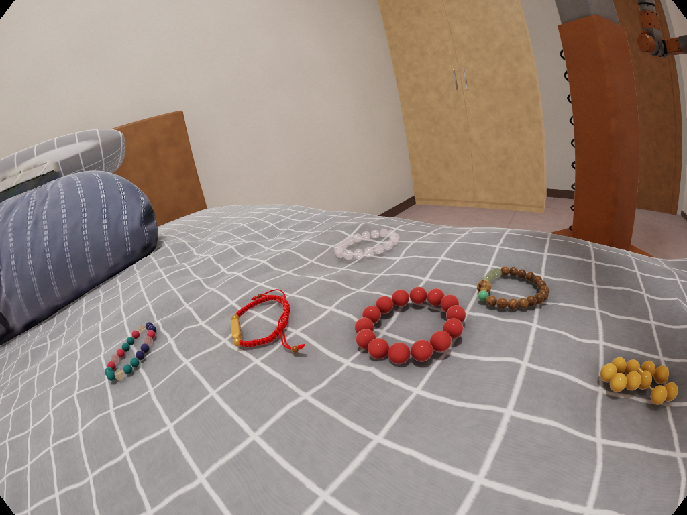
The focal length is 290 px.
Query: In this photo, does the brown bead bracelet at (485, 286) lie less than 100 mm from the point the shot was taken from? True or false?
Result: False
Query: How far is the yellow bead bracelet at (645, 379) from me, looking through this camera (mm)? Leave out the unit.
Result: 81
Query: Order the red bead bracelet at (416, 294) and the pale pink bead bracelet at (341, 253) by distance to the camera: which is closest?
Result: red bead bracelet
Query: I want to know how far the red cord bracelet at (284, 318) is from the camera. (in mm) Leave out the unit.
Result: 213
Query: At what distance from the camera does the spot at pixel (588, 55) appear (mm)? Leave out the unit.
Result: 351
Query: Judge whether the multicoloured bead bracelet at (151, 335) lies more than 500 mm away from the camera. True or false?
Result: False
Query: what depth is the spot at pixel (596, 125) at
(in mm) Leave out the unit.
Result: 419
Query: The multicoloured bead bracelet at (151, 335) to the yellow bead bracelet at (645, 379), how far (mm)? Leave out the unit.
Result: 366
